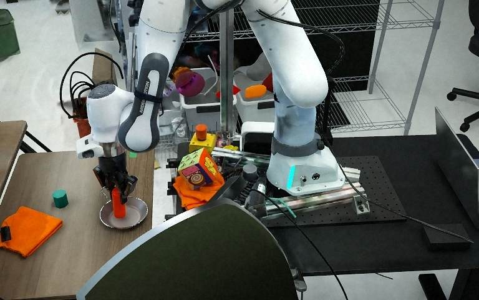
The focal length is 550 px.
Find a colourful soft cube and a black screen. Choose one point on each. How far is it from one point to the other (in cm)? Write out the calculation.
Colourful soft cube: at (190, 166), depth ≈ 155.7 cm
Black screen: at (464, 185), depth ≈ 153.3 cm
Difference across the image ≈ 77.0 cm
Depth difference = 155.7 − 153.3 = 2.4 cm
Distance = √(difference across the image² + depth difference²) = √(77.0² + 2.4²) = 77.0 cm
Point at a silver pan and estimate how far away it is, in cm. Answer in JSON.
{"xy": [136, 214], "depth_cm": 159.9}
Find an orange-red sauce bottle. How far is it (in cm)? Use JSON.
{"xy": [120, 209], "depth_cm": 155.7}
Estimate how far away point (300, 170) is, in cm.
150.1
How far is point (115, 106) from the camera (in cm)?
135.5
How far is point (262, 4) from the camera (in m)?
1.229
